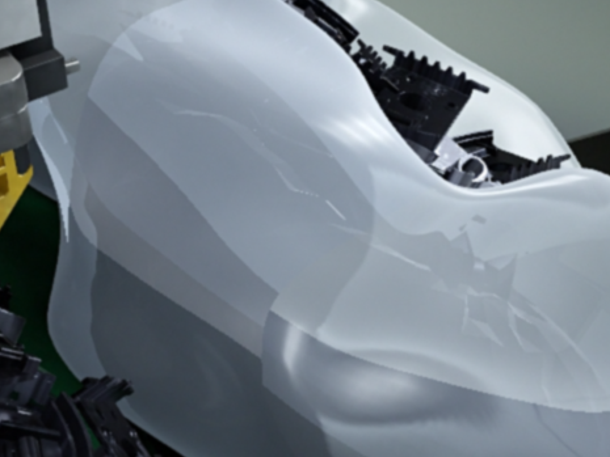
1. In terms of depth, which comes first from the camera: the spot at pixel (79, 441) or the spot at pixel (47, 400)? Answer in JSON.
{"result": "spot at pixel (79, 441)"}
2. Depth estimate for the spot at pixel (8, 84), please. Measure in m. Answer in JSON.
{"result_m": 0.217}
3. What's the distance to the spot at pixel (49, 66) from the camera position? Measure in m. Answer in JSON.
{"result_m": 0.235}
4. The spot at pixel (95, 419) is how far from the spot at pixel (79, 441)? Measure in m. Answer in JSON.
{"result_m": 0.035}
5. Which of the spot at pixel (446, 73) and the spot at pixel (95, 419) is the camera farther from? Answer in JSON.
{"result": "spot at pixel (446, 73)"}
